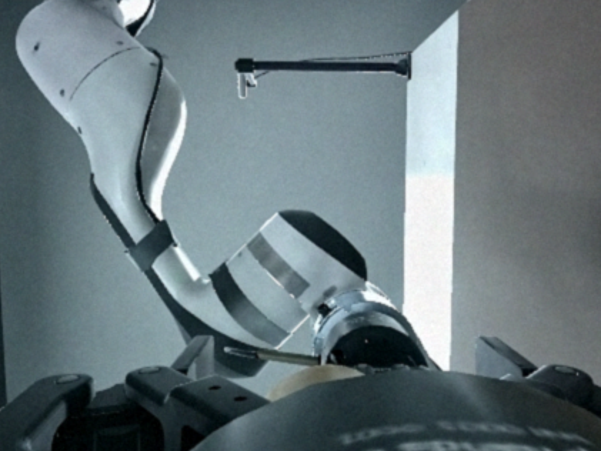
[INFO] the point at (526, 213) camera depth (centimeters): 66.4
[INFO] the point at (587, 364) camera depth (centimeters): 53.4
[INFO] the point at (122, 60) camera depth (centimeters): 47.9
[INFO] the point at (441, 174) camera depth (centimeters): 106.9
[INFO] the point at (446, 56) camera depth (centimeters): 101.3
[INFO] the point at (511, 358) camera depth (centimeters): 14.3
